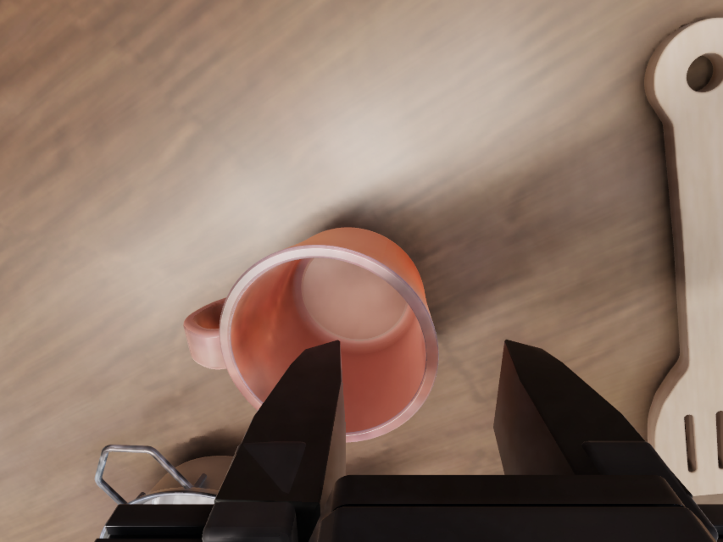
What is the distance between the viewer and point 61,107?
0.157m

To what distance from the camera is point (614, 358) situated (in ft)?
0.505

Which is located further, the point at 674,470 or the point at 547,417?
the point at 674,470

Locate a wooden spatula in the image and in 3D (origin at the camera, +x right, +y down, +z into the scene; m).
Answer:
[719, 423], at (0.122, 0.052, 0.150)

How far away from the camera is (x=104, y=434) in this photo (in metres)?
0.209

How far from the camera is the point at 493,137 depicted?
5.35 inches

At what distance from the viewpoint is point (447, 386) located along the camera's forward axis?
0.555 feet

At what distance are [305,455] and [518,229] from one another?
10.5 cm

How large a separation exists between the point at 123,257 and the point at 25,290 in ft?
0.157

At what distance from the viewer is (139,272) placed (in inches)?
6.89

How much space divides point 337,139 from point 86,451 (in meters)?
0.185

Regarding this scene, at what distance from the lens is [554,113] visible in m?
0.131

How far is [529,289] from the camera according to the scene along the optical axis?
150 mm

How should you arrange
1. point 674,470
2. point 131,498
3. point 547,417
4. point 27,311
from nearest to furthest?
point 547,417
point 674,470
point 27,311
point 131,498

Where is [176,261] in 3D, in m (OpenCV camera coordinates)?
(-0.067, -0.004, 0.170)

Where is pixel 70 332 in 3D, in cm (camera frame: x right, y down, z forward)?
(-11.8, 2.5, 19.1)

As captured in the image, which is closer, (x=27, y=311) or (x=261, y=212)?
(x=261, y=212)
